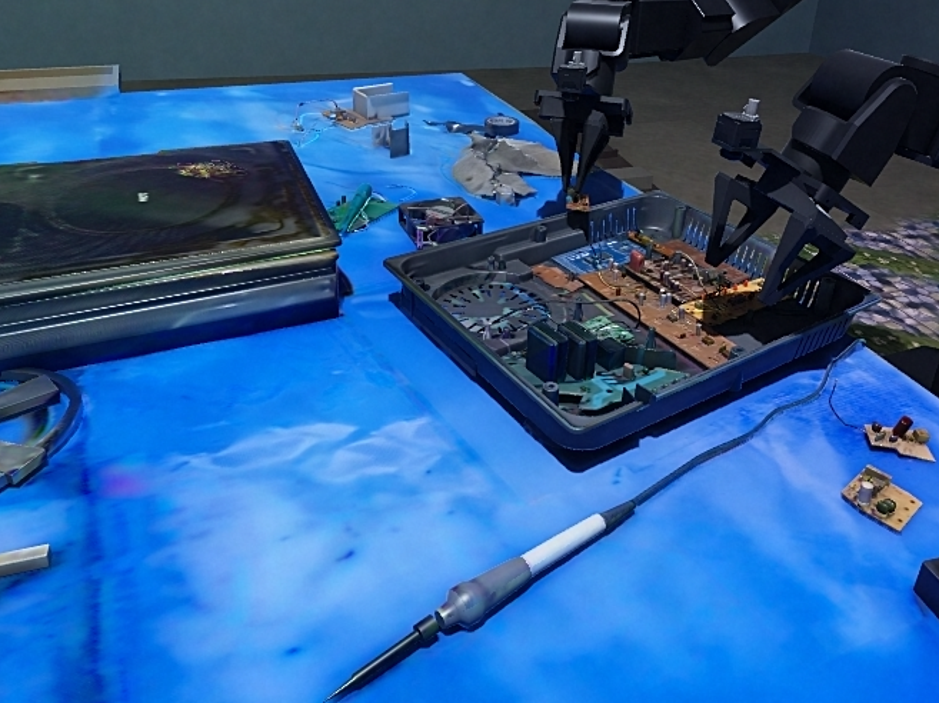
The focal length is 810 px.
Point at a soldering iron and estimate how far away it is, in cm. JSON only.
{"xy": [479, 593], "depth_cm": 45.6}
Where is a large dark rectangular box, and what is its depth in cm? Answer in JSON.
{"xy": [132, 282], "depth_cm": 67.8}
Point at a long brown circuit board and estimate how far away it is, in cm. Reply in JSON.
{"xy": [702, 346], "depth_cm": 71.2}
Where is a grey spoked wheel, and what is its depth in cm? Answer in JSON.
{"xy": [9, 460], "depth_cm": 54.5}
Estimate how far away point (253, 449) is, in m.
0.586
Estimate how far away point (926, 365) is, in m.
1.538
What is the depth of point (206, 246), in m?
0.722
